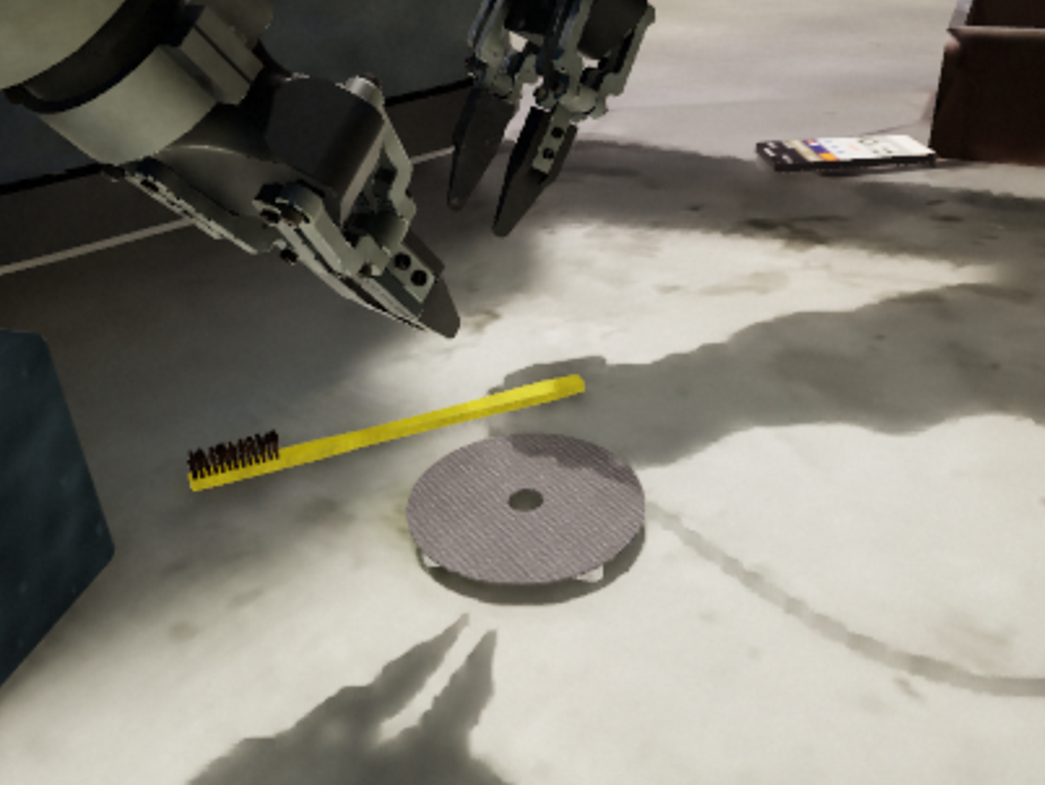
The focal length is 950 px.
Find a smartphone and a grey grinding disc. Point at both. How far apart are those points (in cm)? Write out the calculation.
Smartphone: at (781, 152), depth ≈ 83.1 cm
Grey grinding disc: at (443, 515), depth ≈ 41.4 cm
Gap in the image plane ≈ 35.4 cm
Depth gap = 83.1 - 41.4 = 41.7 cm
Distance = sqrt(gap in the image plane^2 + depth gap^2) = sqrt(35.4^2 + 41.7^2) = 54.7 cm
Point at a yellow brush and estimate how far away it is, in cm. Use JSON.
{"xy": [466, 411], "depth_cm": 49.2}
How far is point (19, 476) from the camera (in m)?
0.350
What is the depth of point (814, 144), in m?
0.846
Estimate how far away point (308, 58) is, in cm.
61.8
